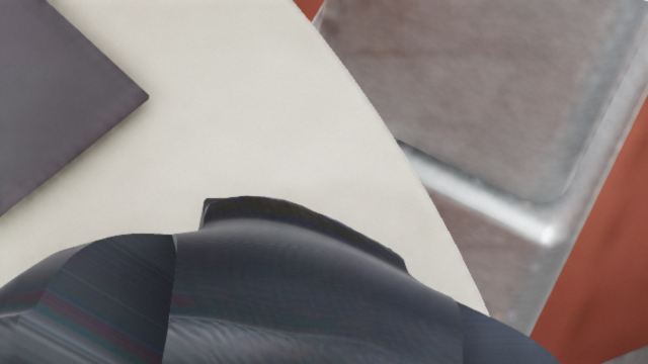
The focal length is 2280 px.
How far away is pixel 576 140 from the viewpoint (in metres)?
0.749

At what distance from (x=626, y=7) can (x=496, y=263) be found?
0.158 metres

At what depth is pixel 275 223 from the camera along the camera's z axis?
1.881ft

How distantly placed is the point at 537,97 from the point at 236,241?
21.8 centimetres

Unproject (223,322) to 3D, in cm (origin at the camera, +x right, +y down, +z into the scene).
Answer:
(-2.3, 3.1, 51.2)

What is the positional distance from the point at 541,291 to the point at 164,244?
0.290 metres

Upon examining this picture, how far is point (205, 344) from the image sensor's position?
0.508 m

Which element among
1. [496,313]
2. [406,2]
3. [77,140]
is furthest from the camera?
[496,313]

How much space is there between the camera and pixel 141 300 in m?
0.555

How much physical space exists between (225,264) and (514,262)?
0.291m

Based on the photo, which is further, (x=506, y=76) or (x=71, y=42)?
(x=506, y=76)

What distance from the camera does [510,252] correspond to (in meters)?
0.799

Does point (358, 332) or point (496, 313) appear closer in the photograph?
point (358, 332)

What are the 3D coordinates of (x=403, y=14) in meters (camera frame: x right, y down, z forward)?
(0.025, -0.054, 0.730)

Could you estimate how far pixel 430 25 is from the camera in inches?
28.66

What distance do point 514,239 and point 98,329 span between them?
0.912 feet

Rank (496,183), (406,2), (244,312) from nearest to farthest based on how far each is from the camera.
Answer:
1. (244,312)
2. (406,2)
3. (496,183)

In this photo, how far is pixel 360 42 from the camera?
755 millimetres

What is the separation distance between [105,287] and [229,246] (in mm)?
33

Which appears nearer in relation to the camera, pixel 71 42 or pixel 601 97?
pixel 71 42

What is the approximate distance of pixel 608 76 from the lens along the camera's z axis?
71.4cm

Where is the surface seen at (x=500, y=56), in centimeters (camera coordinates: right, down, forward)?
(5.6, -4.0, 72.4)

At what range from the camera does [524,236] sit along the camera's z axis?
78.9 cm
